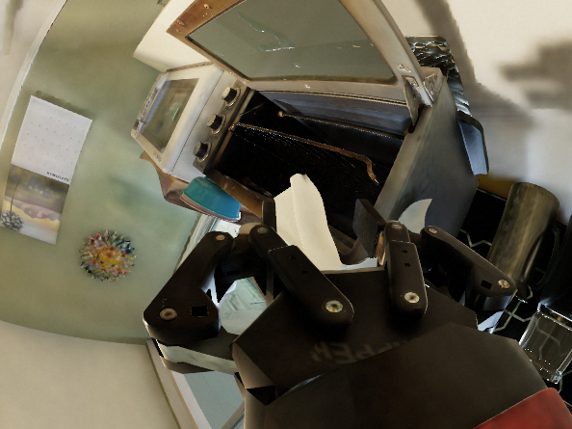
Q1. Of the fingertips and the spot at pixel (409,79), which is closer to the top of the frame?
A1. The spot at pixel (409,79).

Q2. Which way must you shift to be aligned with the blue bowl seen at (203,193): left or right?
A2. Left.

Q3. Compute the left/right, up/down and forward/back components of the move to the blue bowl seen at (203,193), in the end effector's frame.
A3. 0.129 m left, 0.090 m down and 0.257 m forward.

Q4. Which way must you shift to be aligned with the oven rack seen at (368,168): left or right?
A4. Right.

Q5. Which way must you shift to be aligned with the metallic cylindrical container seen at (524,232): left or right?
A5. Right.

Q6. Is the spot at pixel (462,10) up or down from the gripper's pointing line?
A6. Up.

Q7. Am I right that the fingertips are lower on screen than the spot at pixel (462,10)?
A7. Yes.

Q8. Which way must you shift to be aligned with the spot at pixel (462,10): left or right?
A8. Right.

